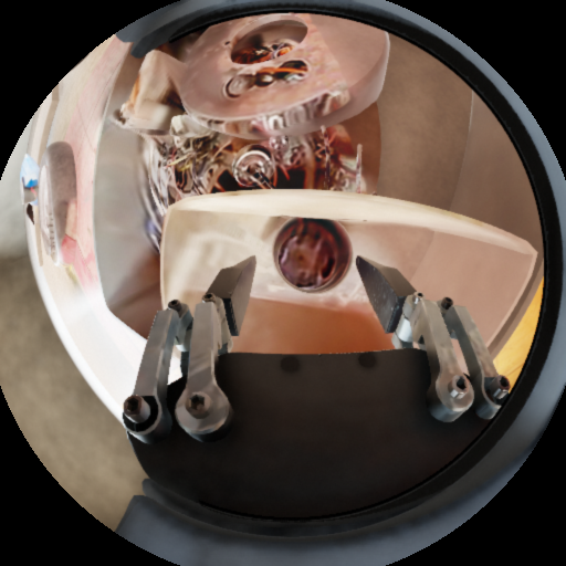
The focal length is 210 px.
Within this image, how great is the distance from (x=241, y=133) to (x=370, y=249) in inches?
5.21

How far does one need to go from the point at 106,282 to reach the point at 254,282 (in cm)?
14.1

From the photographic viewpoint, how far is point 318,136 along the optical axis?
122 millimetres

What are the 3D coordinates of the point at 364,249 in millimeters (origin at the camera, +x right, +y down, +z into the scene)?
(67, -28, 160)

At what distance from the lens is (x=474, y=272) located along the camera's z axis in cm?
7.2

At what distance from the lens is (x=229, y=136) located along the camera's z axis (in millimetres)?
127

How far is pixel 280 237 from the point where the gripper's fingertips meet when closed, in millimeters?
28

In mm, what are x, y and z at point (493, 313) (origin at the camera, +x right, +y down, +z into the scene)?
(84, 12, 52)

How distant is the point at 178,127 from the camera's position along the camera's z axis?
0.11 metres

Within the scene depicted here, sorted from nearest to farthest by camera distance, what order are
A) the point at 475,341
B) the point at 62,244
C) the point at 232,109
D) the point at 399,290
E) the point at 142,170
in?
the point at 475,341
the point at 399,290
the point at 232,109
the point at 142,170
the point at 62,244

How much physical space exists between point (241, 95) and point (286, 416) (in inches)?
6.52

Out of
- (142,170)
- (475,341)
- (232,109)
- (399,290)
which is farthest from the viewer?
(142,170)

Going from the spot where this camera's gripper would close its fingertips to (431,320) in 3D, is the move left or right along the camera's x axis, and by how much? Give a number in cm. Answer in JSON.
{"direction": "right", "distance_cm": 2.8}

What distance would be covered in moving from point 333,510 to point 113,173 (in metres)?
0.20

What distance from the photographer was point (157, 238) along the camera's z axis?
0.18 meters

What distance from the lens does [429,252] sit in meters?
0.13

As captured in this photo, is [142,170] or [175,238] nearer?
[175,238]

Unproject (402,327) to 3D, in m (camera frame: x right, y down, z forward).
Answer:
(0.048, 0.018, 0.072)

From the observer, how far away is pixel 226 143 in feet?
0.42

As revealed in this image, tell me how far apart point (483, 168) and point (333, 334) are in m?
0.16

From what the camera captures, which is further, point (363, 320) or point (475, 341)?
point (363, 320)

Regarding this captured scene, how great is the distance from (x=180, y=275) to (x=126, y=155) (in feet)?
0.41

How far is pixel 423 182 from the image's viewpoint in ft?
0.41

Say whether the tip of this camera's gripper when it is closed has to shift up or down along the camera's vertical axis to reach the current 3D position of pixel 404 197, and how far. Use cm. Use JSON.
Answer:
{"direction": "up", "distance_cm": 5.2}

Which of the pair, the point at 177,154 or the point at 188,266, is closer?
the point at 188,266

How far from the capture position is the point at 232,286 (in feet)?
0.28

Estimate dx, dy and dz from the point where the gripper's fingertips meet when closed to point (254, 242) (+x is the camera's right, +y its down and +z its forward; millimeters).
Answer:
(-36, -13, 14)
